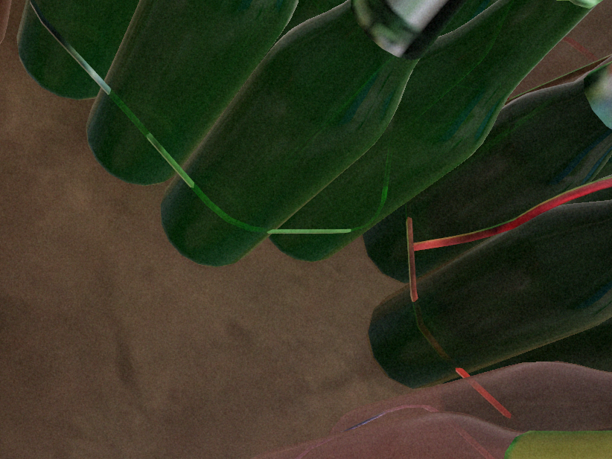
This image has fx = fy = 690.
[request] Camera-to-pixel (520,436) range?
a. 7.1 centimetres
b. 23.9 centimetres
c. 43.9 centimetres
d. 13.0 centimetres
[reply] b
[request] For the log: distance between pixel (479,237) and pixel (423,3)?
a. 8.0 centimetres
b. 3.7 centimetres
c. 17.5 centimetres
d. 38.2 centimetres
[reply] c
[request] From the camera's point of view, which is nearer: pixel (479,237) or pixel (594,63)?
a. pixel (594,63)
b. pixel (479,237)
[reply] b
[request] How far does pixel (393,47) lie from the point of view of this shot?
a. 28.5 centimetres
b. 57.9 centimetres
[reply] a
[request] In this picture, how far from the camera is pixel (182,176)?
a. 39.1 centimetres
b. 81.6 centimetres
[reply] a
